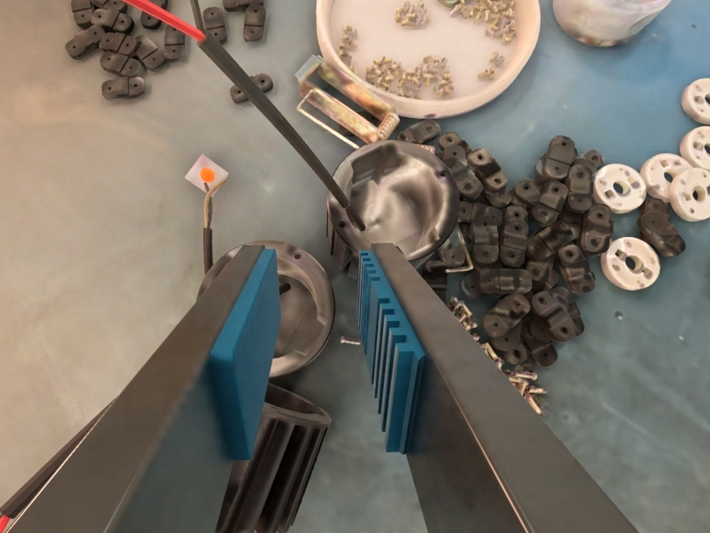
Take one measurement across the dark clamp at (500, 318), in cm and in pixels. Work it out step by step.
Real size ≈ 2.4 cm
Opposite edges: (486, 332), (525, 297)
Size in pixels = √((525 − 486)² + (332 − 297)²) = 52 px
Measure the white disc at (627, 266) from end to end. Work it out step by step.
Real size ≈ 2.6 cm
Opposite edges: (612, 282), (649, 245)
Size in pixels = √((649 − 612)² + (282 − 245)²) = 52 px
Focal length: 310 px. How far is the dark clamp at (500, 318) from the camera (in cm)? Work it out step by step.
Depth = focal length × real size / size in pixels = 310 × 2.4 / 52 = 14.3 cm
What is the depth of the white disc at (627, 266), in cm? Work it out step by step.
Depth = focal length × real size / size in pixels = 310 × 2.6 / 52 = 15.5 cm
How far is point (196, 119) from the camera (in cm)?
16.7
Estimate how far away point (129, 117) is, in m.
0.168
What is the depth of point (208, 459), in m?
0.039
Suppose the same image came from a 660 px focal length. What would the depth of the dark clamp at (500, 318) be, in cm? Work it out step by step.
Depth = focal length × real size / size in pixels = 660 × 2.4 / 52 = 30.5 cm
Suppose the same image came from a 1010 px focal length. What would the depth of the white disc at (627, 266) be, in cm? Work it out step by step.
Depth = focal length × real size / size in pixels = 1010 × 2.6 / 52 = 50.5 cm
